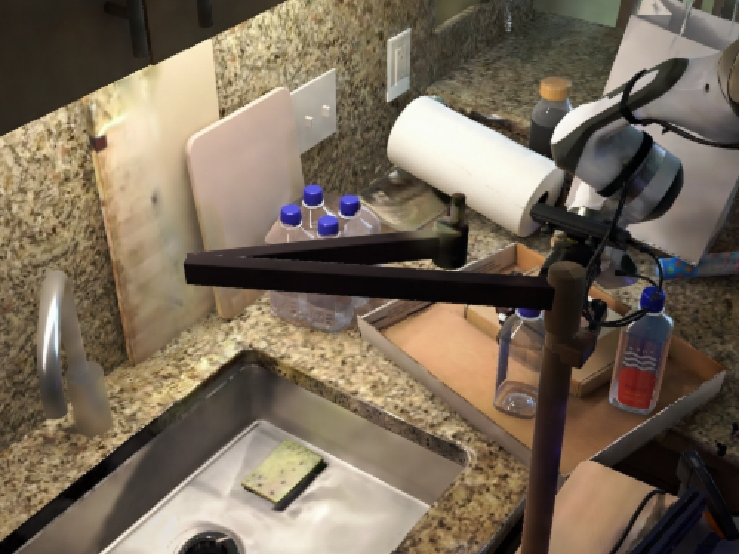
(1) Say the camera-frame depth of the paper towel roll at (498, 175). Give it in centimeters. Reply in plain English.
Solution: I'd estimate 167 centimeters.
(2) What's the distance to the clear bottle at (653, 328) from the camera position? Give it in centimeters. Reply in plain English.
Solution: Roughly 131 centimeters from the viewpoint.
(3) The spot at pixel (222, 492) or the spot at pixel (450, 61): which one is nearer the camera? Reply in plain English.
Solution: Looks like the spot at pixel (222, 492).
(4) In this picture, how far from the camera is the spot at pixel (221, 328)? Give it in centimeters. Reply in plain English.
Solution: That's 153 centimeters.
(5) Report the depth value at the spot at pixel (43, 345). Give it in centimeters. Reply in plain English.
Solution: The camera is 107 centimeters from the spot at pixel (43, 345).
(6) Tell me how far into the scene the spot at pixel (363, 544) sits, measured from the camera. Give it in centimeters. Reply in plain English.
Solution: 138 centimeters or so.
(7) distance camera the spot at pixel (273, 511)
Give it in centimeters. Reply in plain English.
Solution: 142 centimeters or so.
